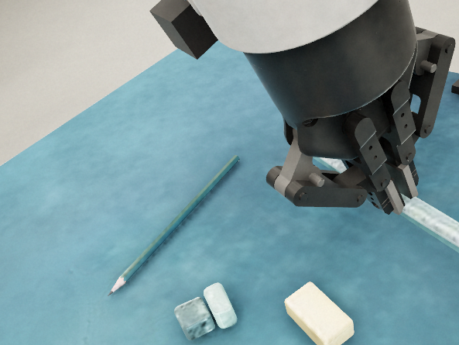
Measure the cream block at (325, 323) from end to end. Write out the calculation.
Physical size ≈ 4.4 cm
Edges: (296, 291), (343, 342)
Apparent size = √((343 - 296)² + (342 - 291)²) = 69 px
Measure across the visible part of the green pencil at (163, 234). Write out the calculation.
Physical size ≈ 17.3 cm
Edges: (107, 296), (238, 155)
Apparent size = √((238 - 107)² + (296 - 155)²) = 192 px
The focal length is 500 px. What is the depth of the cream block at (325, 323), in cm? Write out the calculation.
Distance = focal length × physical size / apparent size = 500 × 4.4 / 69 = 31.9 cm
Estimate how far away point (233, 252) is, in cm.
39.4
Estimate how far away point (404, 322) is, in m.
0.321
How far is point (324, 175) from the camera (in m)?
0.292
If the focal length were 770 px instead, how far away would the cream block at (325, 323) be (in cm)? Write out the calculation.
Distance = focal length × physical size / apparent size = 770 × 4.4 / 69 = 49.1 cm
